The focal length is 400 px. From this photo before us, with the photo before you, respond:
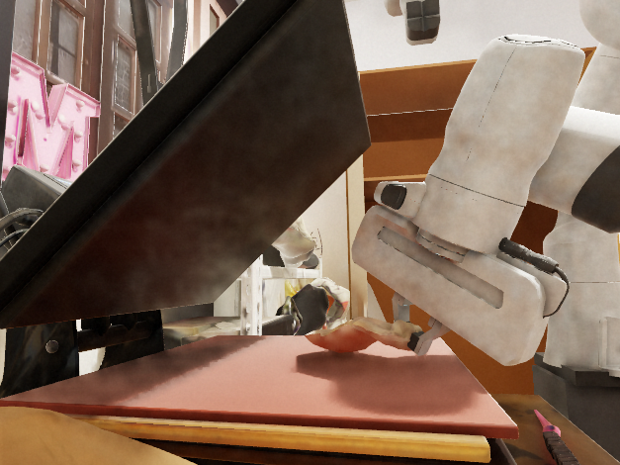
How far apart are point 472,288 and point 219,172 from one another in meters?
0.246

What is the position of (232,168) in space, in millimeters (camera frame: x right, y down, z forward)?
(-73, -60, 379)

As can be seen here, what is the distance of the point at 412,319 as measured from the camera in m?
2.096

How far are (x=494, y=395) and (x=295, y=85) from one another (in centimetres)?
49.8

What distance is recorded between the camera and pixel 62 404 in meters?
0.300

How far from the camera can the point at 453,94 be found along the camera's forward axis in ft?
6.657

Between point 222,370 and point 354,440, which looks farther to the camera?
point 222,370

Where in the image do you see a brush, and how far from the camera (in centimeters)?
(559, 448), 33.5 centimeters

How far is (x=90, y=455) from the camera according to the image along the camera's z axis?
0.135m

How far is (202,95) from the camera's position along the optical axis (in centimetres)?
29.1

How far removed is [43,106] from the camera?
0.729m

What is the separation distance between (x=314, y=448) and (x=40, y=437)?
15.8 centimetres

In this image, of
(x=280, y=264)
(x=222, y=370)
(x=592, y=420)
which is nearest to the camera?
(x=222, y=370)

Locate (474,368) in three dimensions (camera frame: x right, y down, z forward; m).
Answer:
(0.830, 0.688, 2.016)

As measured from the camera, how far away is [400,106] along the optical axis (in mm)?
2157

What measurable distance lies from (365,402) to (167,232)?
0.233m

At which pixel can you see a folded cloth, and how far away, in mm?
[393, 336], 386 mm

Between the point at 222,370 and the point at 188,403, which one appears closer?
the point at 188,403

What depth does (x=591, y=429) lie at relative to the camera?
61.3cm
